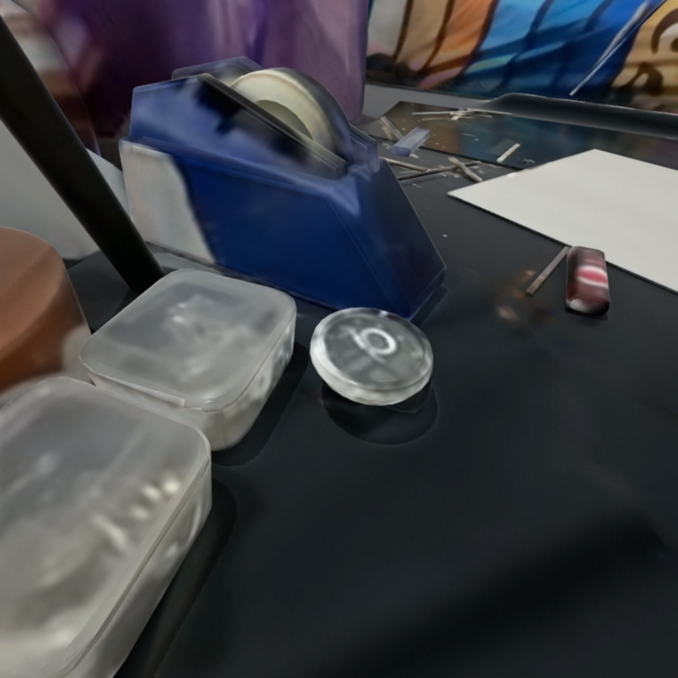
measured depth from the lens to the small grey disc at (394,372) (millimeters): 167
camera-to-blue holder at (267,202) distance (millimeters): 223
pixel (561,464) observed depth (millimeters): 167
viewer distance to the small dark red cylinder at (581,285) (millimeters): 250
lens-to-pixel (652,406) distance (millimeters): 195
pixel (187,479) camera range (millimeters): 124
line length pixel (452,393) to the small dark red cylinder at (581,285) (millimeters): 115
